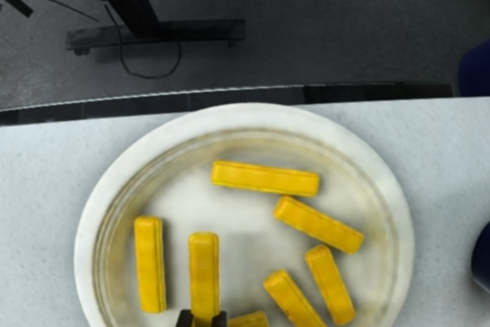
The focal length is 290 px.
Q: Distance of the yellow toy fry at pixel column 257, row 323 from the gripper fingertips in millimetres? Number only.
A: 31
